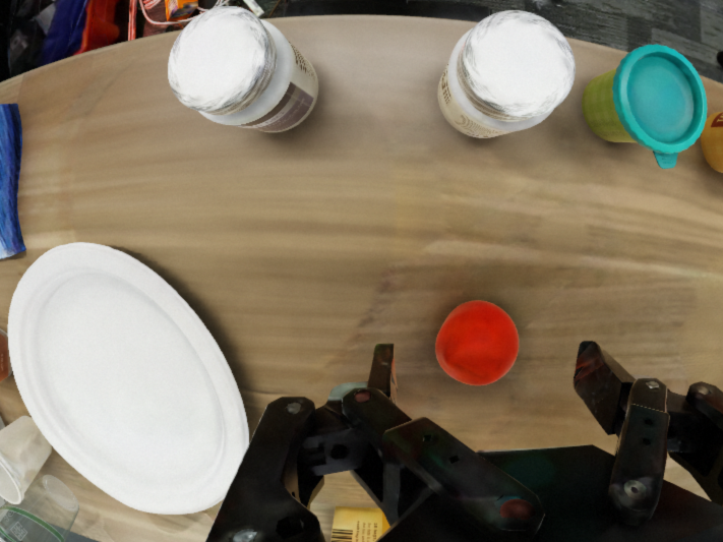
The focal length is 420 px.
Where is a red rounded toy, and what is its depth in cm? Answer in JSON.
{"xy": [467, 350], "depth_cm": 20.1}
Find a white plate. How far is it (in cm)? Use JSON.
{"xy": [173, 402], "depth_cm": 25.3}
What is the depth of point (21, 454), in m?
0.229
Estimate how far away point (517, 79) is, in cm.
12.4
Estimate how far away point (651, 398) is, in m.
0.110
